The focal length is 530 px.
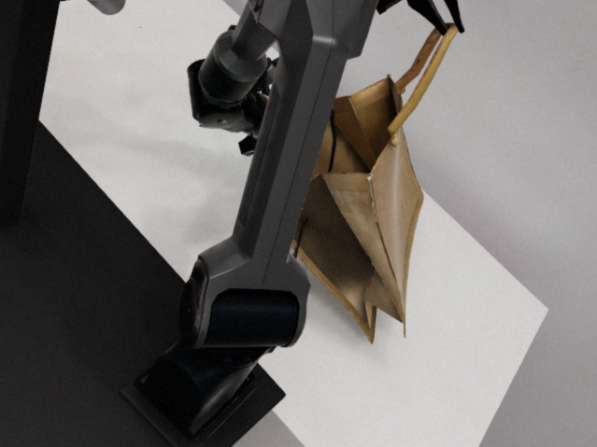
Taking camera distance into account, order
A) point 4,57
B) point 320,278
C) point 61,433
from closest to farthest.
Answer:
1. point 4,57
2. point 61,433
3. point 320,278

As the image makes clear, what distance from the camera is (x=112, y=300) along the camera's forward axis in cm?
59.5

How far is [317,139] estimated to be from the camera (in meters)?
0.40

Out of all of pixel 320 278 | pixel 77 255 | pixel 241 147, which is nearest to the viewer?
pixel 77 255

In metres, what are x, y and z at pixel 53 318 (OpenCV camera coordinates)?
(-0.239, 0.094, 0.556)

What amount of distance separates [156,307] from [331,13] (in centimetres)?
38.3

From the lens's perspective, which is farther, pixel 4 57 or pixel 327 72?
pixel 4 57

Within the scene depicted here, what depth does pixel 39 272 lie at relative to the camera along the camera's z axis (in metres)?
0.58

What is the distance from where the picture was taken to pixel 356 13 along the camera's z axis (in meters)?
0.39

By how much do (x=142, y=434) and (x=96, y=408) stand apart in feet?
0.16

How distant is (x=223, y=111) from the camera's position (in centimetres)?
61.5

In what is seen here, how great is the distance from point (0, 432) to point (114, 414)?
0.09m

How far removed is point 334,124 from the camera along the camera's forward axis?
732mm

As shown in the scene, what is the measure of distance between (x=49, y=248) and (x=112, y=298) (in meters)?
0.09

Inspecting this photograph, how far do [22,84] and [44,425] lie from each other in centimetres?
29.2

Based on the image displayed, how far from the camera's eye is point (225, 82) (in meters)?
0.57

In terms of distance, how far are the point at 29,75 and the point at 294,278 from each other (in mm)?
280

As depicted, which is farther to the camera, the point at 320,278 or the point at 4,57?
the point at 320,278

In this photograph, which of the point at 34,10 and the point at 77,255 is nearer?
the point at 34,10

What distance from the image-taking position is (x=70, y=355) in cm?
53.8

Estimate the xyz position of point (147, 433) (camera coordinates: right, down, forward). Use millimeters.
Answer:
(-139, 196, 518)

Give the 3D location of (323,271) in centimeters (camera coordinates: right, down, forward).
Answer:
(3.6, 6.5, 73.0)

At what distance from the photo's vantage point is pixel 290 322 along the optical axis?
0.46 meters
